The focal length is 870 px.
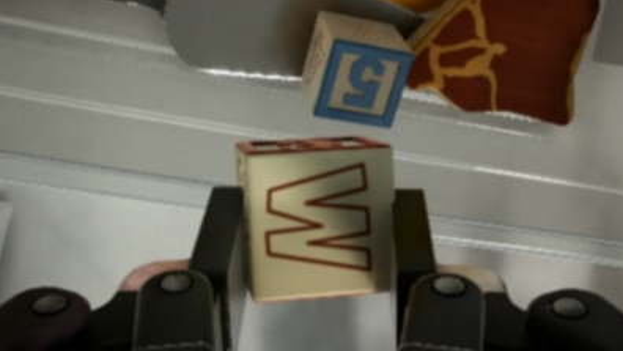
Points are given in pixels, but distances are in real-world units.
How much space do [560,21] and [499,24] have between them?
27 millimetres

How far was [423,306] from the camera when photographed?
13.5cm

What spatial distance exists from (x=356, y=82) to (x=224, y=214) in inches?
5.55

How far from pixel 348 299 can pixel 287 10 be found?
0.399 feet

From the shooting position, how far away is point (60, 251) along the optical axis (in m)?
0.333

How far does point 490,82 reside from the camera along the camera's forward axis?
1.076ft

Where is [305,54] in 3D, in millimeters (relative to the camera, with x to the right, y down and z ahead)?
(-2, -46, 326)

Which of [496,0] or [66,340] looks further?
[496,0]

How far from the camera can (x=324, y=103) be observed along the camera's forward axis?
0.303 metres

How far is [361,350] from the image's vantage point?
364 millimetres

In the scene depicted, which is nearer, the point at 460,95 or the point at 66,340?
the point at 66,340

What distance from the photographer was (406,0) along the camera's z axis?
0.323 metres

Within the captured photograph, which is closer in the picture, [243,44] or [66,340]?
[66,340]

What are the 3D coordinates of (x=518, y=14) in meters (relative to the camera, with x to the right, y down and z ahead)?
(0.079, -0.061, 0.325)

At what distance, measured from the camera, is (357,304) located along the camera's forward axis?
0.360 meters

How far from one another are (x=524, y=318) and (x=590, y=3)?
22.6 centimetres

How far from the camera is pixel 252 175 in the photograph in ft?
0.557
